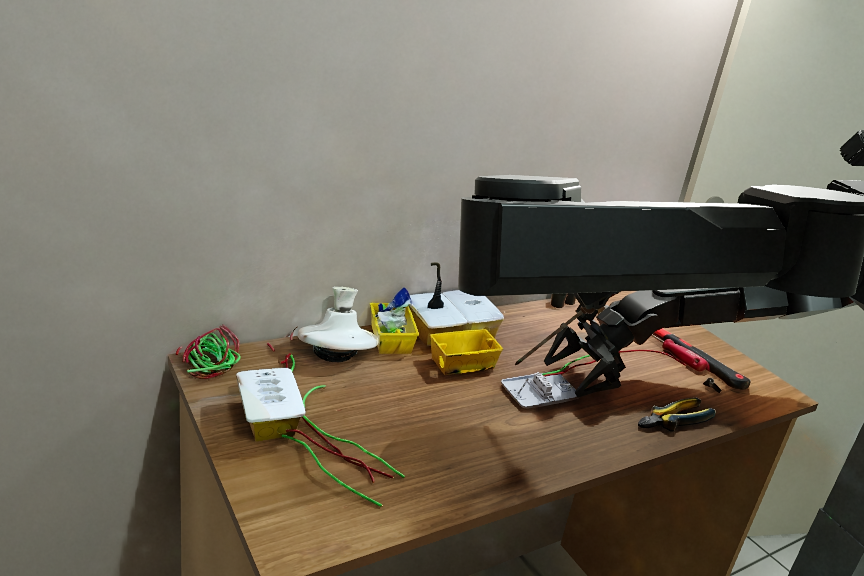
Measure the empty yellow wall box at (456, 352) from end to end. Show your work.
Physical span ≈ 12.4 cm
Endpoints: (432, 355), (501, 347)
Apparent span = √((501 − 432)² + (355 − 347)²) = 69 px
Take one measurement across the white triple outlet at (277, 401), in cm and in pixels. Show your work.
Physical span ≈ 8.1 cm
Endpoints: (244, 409), (300, 396)
Apparent span = √((300 − 244)² + (409 − 396)²) = 57 px
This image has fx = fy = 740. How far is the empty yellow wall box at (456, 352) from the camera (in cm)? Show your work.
Distance = focal length × physical span / apparent span = 740 × 12.4 / 69 = 133.0 cm
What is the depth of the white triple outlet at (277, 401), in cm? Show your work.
Distance = focal length × physical span / apparent span = 740 × 8.1 / 57 = 105.2 cm
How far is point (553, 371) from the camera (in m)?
1.333
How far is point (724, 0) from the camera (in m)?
1.511
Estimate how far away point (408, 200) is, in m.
1.309
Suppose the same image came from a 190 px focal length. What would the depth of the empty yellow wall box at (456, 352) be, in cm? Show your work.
Distance = focal length × physical span / apparent span = 190 × 12.4 / 69 = 34.1 cm
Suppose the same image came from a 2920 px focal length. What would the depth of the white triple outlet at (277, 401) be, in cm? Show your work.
Distance = focal length × physical span / apparent span = 2920 × 8.1 / 57 = 414.9 cm
